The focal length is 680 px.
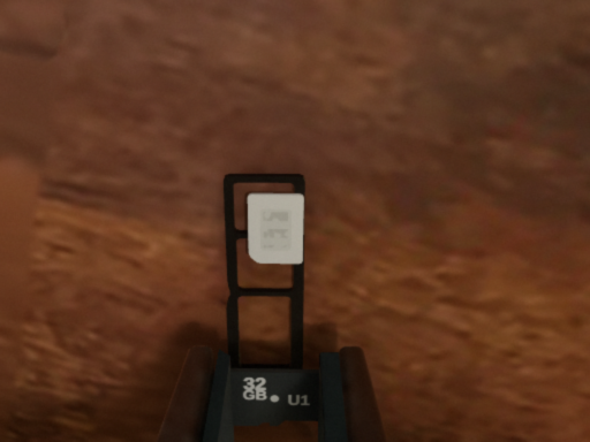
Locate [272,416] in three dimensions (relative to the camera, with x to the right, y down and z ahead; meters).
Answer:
(-0.004, 0.032, 0.110)

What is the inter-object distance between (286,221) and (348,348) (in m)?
0.02

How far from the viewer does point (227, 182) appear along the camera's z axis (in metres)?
0.11

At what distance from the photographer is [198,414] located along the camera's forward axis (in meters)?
0.09

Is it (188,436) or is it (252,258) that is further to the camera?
(252,258)

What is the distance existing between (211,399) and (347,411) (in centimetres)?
2.0

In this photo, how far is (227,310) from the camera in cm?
11.9

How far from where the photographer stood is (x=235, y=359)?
0.404ft

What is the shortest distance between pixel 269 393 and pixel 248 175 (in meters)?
0.04

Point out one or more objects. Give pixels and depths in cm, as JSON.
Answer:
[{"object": "white sim card", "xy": [273, 225], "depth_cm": 11.0}, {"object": "black sim tray", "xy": [233, 325], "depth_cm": 12.0}, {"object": "black memory card", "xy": [257, 385], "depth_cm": 10.8}]

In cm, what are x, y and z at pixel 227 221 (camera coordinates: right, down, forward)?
(-1.1, 0.0, 11.2)

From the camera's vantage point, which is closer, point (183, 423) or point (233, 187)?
point (183, 423)

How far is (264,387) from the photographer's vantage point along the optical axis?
0.11 m

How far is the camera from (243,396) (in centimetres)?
10.8

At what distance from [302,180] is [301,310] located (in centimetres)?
2.4

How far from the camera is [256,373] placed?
0.11 metres

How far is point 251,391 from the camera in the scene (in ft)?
0.35
